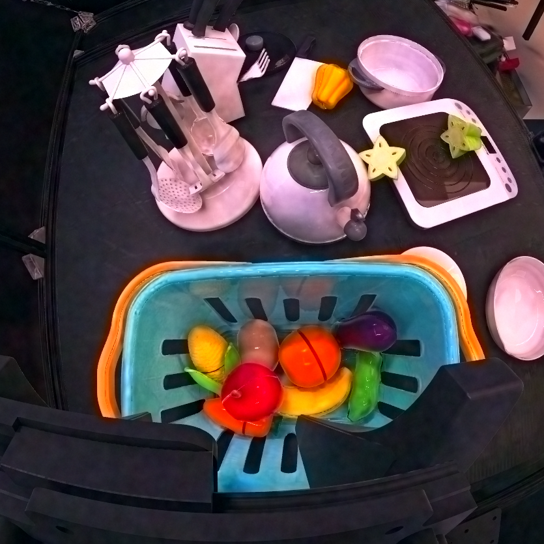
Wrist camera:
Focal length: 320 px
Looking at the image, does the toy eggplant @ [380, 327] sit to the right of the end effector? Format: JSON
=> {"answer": true}
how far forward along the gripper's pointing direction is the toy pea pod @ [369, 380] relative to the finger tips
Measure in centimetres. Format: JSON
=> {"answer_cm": 9.4}
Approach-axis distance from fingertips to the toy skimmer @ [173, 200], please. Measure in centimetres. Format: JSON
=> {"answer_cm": 23.1}
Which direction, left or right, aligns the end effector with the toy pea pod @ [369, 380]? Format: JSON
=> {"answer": "right"}
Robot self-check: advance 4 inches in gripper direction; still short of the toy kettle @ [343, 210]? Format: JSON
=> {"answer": true}
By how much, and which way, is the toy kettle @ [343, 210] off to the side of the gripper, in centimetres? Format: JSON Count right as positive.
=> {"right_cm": 11.0}
